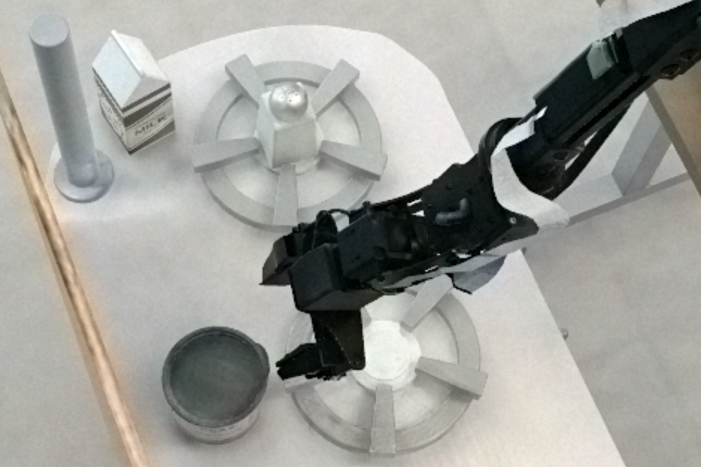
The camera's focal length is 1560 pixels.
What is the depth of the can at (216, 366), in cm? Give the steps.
Real span: about 8.0 cm
Edge pixels: (198, 441), (227, 326)
Apparent span = sqrt((227 - 198)^2 + (441 - 326)^2) = 119 px
Distance from the camera = focal length * real span / apparent span = 1560 * 8.0 / 119 = 104.9 cm
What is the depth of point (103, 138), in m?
1.10
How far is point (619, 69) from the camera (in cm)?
72.4
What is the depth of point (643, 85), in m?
0.74
